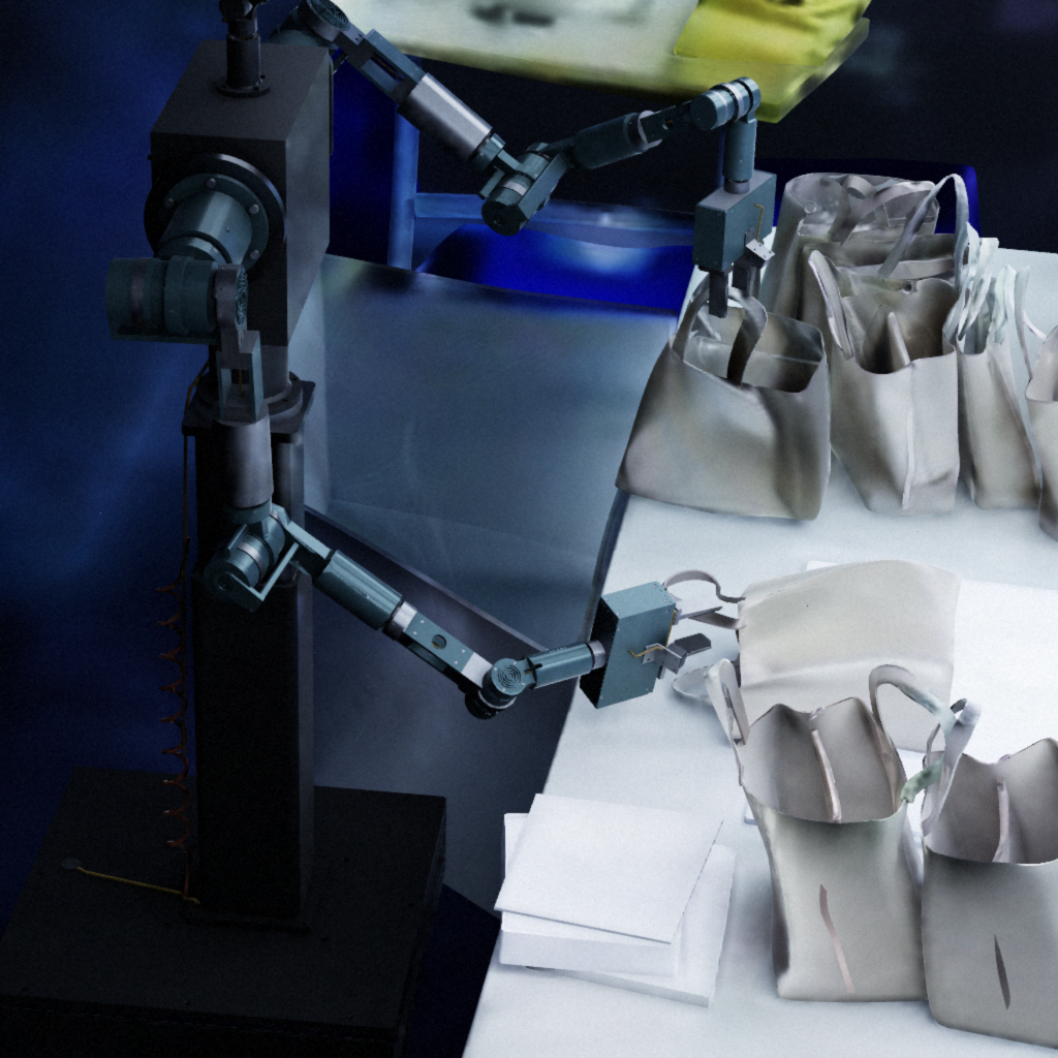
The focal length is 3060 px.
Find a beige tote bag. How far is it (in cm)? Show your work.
Location: (759, 440)
Opposite edges: (711, 513), (776, 314)
Span in pixels = sqrt((776 - 711)^2 + (513 - 314)^2) = 209 px
Actual span ≈ 29.3 cm
Depth = focal length * actual span / span in pixels = 3060 * 29.3 / 209 = 429.0 cm
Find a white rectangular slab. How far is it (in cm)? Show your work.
Location: (573, 852)
Opposite edges: (517, 845), (697, 880)
Span in pixels = sqrt((697 - 517)^2 + (880 - 845)^2) = 183 px
Actual span ≈ 20.8 cm
Depth = focal length * actual span / span in pixels = 3060 * 20.8 / 183 = 347.8 cm
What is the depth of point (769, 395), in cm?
409.8
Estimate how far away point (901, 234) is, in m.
4.39
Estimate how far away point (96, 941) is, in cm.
417.1
